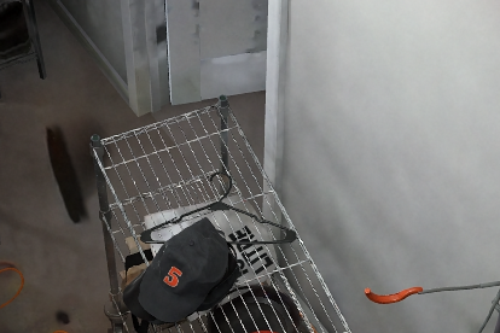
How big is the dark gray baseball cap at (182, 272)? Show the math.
Physical size: about 27.3 cm
Edges: (150, 313), (218, 229)
Apparent size = sqrt((218 - 150)^2 + (313 - 229)^2) = 108 px
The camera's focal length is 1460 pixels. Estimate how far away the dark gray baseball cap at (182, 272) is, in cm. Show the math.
Distance = focal length * physical size / apparent size = 1460 * 27.3 / 108 = 369.1 cm
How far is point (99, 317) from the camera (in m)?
4.812
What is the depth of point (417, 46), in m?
3.367
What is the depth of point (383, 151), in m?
3.778
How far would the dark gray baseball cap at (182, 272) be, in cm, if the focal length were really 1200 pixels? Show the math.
Distance = focal length * physical size / apparent size = 1200 * 27.3 / 108 = 303.3 cm
